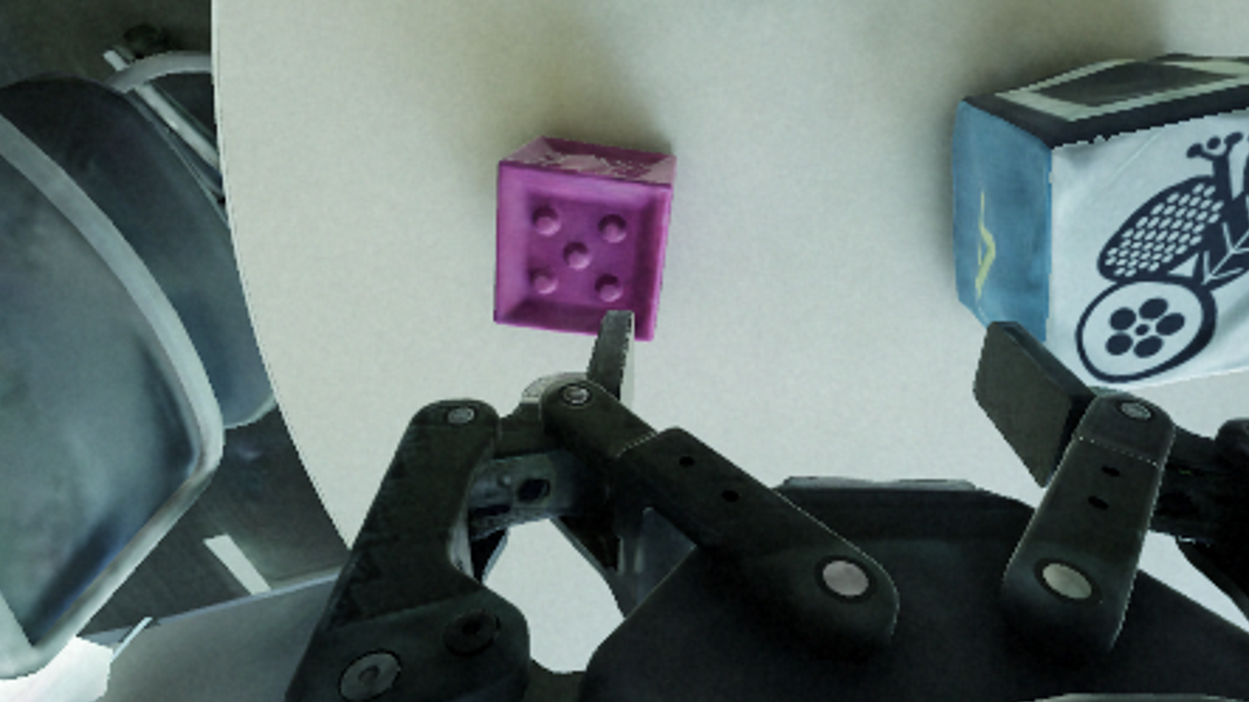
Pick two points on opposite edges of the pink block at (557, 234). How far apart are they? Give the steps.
Physical size ≈ 5.3 cm
Endpoints: (496, 227), (664, 248)
Apparent size = sqrt((664 - 496)^2 + (248 - 227)^2) = 169 px
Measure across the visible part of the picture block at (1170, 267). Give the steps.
Physical size ≈ 10.4 cm
Endpoints: (1170, 53), (1170, 383)
Apparent size = 383 - 53 = 330 px
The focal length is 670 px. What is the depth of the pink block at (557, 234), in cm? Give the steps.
Depth = focal length * physical size / apparent size = 670 * 5.3 / 169 = 21.0 cm
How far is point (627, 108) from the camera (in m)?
0.244
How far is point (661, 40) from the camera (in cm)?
23.4
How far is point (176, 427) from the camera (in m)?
0.649
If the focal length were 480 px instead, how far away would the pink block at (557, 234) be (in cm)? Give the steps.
Depth = focal length * physical size / apparent size = 480 * 5.3 / 169 = 15.1 cm
